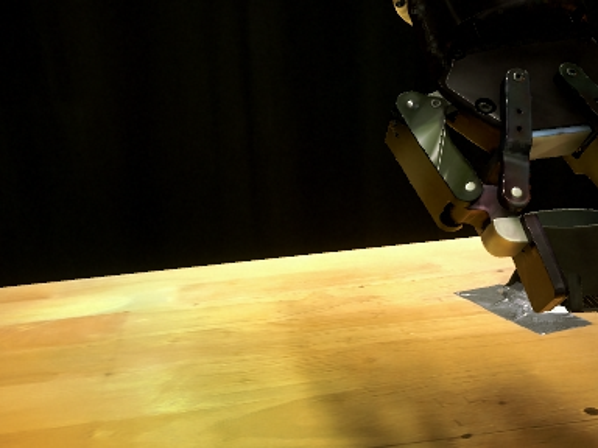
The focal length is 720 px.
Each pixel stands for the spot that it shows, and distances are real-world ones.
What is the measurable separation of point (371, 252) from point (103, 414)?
431 mm

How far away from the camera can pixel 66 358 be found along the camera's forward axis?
1.834 feet

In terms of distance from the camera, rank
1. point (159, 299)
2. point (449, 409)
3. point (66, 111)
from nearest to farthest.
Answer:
point (449, 409) → point (159, 299) → point (66, 111)

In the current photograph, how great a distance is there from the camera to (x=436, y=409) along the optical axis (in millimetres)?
432

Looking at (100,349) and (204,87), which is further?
(204,87)

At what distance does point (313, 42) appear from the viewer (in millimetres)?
1023

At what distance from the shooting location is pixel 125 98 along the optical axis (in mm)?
1021

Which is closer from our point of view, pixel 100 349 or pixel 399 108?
pixel 399 108

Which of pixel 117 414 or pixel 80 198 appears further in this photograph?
pixel 80 198

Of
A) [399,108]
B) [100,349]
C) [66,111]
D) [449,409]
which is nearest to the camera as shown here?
[399,108]

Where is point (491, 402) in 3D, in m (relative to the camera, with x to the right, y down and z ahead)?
(0.115, 0.107, 0.437)

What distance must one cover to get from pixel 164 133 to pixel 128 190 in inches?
3.96

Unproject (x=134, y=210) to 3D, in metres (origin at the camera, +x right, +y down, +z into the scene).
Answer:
(-0.244, -0.020, 1.062)

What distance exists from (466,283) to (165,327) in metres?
0.280

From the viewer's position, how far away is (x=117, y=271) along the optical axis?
1078 mm

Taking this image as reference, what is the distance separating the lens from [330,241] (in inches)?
42.64

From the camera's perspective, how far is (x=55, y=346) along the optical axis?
0.589 m

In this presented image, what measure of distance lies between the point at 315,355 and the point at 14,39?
0.654 m

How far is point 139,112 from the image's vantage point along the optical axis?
1.030 m

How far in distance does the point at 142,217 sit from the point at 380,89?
396mm

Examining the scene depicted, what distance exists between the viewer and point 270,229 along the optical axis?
1.088 m

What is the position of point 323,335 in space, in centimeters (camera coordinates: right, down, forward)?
(1.9, 8.8, 57.0)

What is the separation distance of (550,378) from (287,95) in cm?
67.3
